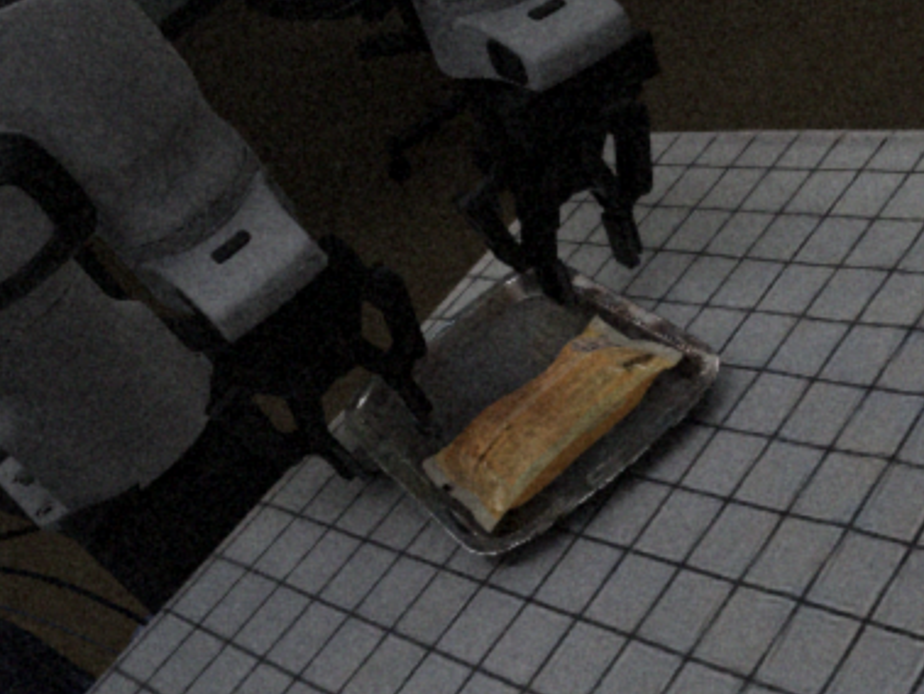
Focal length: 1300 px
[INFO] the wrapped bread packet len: 0.149 m
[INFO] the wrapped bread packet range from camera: 0.752 m
